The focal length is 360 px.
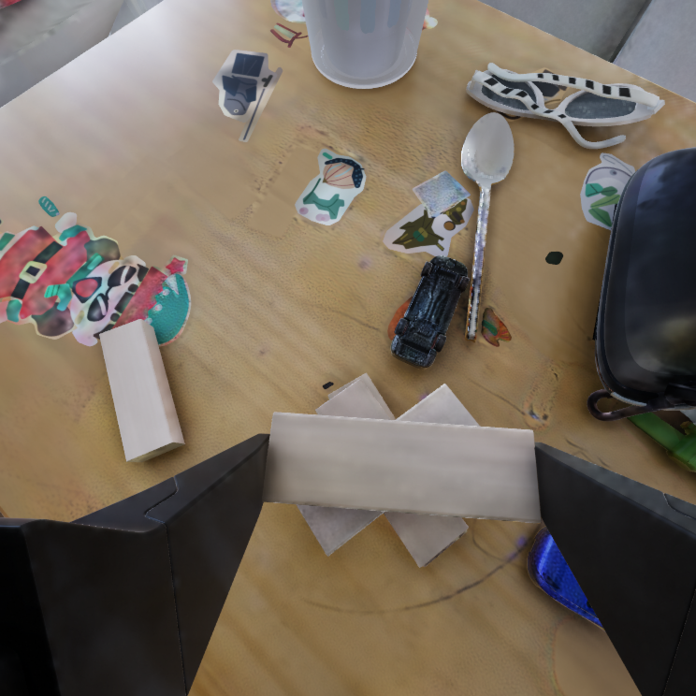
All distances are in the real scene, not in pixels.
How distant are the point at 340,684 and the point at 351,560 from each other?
0.05m

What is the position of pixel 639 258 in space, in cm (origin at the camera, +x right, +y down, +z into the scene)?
(15.1, -4.6, 18.4)

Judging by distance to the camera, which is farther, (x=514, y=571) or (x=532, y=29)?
(x=532, y=29)

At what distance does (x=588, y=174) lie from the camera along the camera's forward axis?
25.2 cm

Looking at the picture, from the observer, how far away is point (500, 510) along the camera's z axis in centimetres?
9.6

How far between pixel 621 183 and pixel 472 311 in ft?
0.50

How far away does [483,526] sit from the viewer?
0.18 m

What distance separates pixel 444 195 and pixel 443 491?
21.3 cm

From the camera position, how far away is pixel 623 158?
0.26m

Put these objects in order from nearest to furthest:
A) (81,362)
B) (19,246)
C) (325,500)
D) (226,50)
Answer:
1. (325,500)
2. (81,362)
3. (19,246)
4. (226,50)

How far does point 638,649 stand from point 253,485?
85 millimetres

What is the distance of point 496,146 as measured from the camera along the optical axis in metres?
0.25

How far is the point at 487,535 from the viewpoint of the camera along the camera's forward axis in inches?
7.13

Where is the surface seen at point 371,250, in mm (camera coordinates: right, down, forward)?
(16, -64, 236)

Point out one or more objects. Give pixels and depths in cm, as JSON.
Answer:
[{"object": "wooden block", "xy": [297, 457], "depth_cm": 10.1}, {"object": "white sunglasses", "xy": [600, 111], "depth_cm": 25.6}, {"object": "black toy car", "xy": [421, 317], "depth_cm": 19.8}, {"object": "spoon", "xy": [477, 165], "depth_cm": 25.3}]

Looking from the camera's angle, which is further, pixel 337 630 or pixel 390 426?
pixel 337 630

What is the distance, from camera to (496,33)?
11.84 inches

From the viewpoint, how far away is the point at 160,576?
5.7 cm
